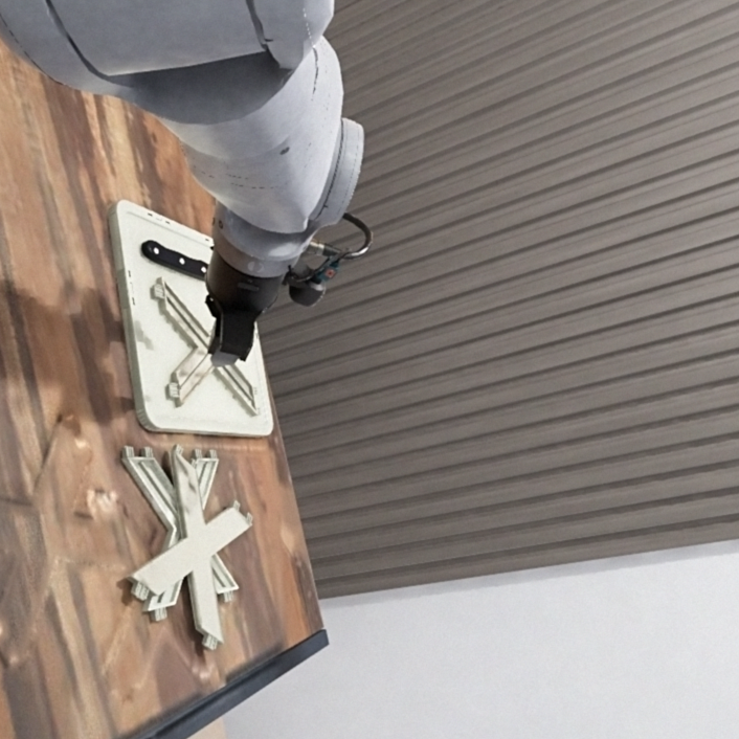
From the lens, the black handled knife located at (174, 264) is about 85.3 centimeters away.
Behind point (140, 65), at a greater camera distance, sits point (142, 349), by 51.5 centimeters.
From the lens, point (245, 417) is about 92.5 centimeters away.
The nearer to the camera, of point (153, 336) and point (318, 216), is point (318, 216).
